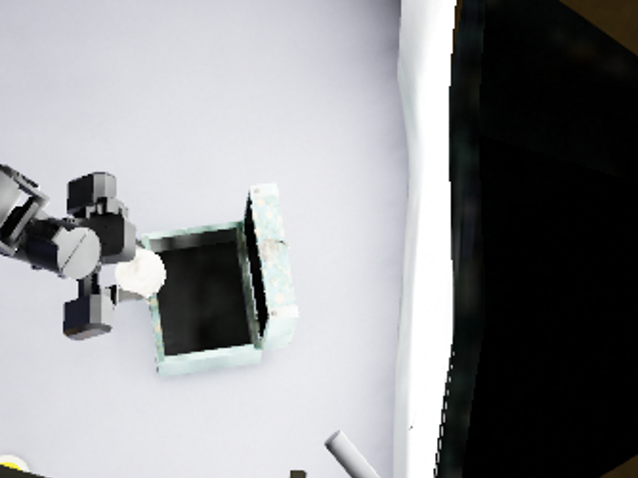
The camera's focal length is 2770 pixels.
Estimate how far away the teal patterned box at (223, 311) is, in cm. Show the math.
Actual size ≈ 16.7 cm
Edges: (211, 225), (231, 366)
Size in the image = √((231 − 211)² + (366 − 225)²) = 142 px
Distance from the camera = focal length × actual size ÷ size in the image = 2770 × 16.7 ÷ 142 = 325.8 cm
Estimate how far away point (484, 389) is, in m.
3.126
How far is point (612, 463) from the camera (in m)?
3.021
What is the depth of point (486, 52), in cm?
306.1
